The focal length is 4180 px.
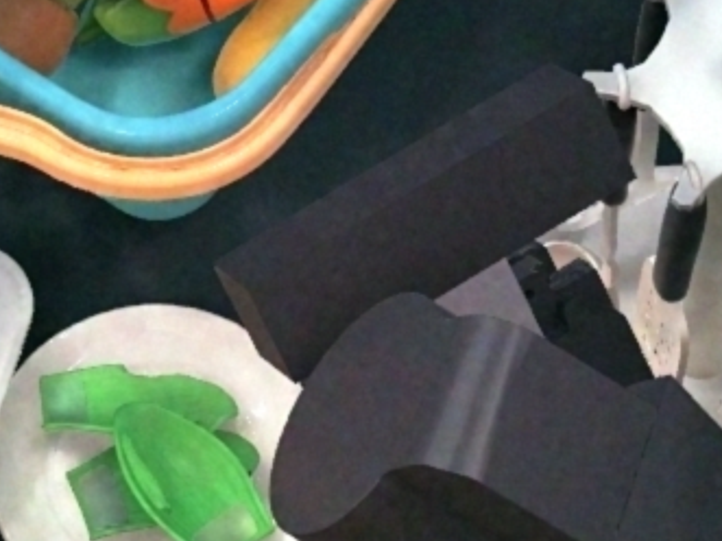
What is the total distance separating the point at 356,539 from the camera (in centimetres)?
85.3

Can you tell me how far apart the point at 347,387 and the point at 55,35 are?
40.6 centimetres

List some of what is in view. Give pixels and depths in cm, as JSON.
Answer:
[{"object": "green toy vegetables", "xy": [199, 505], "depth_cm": 121.9}, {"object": "teal basket", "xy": [184, 151], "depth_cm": 115.0}]

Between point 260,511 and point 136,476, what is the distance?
0.124 ft

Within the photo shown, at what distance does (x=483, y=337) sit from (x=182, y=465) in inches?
15.35

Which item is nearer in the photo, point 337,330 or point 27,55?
point 337,330

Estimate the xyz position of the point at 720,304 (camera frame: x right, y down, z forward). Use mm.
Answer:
(102, 10, 1184)

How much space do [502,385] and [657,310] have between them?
1.012 ft

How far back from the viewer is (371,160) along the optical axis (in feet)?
4.22

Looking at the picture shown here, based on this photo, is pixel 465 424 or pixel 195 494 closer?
pixel 465 424

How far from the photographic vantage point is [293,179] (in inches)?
50.46

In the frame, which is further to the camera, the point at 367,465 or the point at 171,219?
the point at 171,219

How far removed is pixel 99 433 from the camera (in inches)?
48.19

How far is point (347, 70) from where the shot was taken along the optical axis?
129.7 centimetres

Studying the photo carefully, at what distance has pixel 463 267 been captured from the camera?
92.2 cm

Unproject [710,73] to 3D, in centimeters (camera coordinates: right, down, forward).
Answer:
(9.0, -5.1, 107.3)

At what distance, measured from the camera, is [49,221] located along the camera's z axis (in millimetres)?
1275

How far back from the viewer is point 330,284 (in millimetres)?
913
